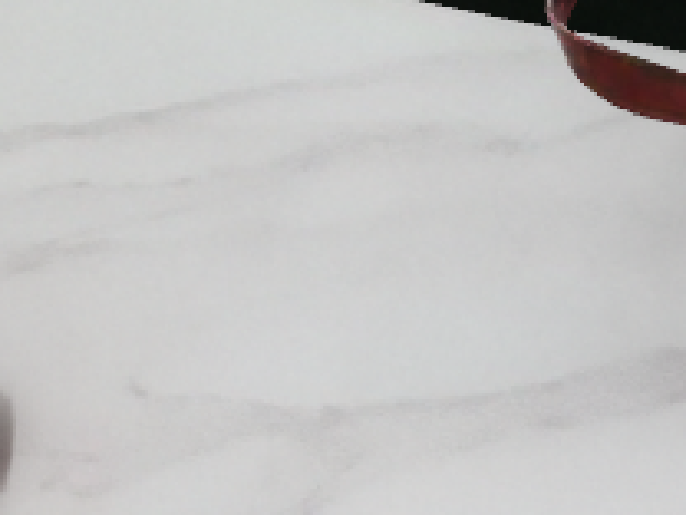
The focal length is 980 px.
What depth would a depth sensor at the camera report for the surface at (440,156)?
approximately 0.56 m

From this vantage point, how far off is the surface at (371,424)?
approximately 0.47 m

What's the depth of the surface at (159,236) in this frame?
approximately 0.57 m

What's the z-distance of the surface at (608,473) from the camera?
approximately 0.42 m

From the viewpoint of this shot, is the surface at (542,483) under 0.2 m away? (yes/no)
no

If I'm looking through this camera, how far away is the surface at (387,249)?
approximately 0.53 m

